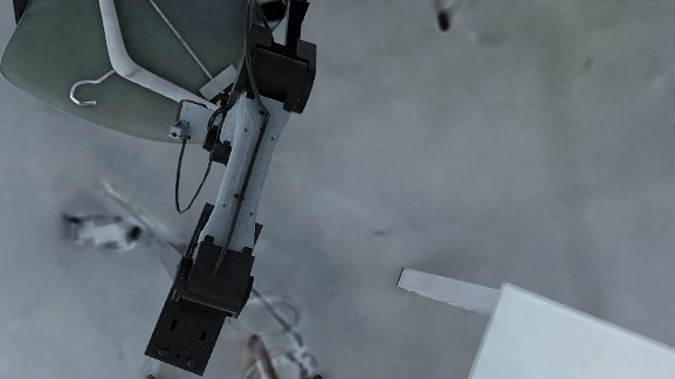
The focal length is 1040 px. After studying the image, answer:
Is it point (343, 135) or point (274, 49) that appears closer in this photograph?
point (274, 49)

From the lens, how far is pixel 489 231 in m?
2.48

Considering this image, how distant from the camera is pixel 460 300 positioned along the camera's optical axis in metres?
1.97

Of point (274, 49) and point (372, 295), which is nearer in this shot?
point (274, 49)

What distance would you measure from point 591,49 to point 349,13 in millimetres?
601

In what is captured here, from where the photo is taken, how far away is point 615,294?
2.54 meters

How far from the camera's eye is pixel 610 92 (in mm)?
2540

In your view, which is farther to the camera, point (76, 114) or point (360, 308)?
point (360, 308)

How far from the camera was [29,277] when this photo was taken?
2.27 m

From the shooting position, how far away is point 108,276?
2298 mm

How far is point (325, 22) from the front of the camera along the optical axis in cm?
240.4

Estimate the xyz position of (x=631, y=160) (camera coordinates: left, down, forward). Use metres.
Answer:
(-0.711, -0.069, 2.548)

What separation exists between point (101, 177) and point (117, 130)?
0.45 m

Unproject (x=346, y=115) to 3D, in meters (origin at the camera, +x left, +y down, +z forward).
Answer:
(-0.021, -0.172, 2.411)

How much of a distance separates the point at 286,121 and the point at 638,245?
1518 millimetres

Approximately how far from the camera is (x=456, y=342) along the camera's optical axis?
245.5 centimetres

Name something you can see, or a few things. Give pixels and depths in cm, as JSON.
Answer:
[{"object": "white clothes hanger", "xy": [139, 77], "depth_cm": 184.8}]

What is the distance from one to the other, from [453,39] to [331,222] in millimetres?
521
